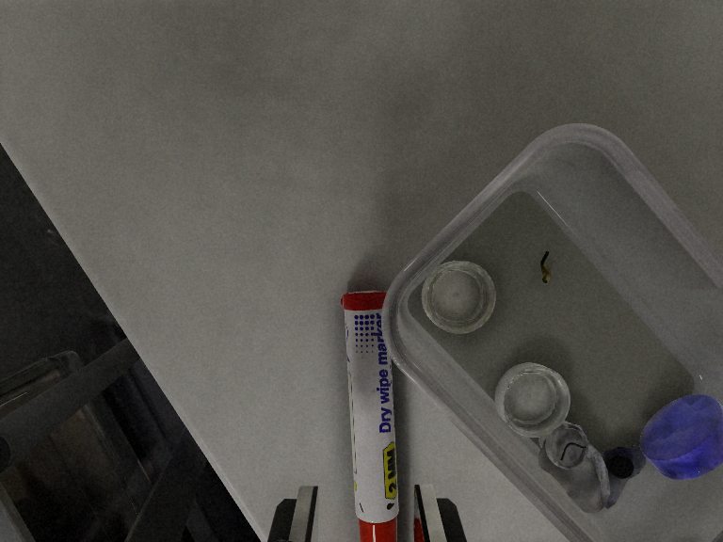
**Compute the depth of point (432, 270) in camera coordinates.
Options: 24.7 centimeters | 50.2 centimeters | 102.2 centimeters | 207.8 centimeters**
24.7 centimeters

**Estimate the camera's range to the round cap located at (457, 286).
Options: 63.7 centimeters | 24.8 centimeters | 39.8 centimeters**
24.8 centimeters

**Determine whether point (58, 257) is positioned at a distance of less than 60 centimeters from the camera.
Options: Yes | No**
No

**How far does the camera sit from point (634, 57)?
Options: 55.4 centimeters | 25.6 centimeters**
25.6 centimeters

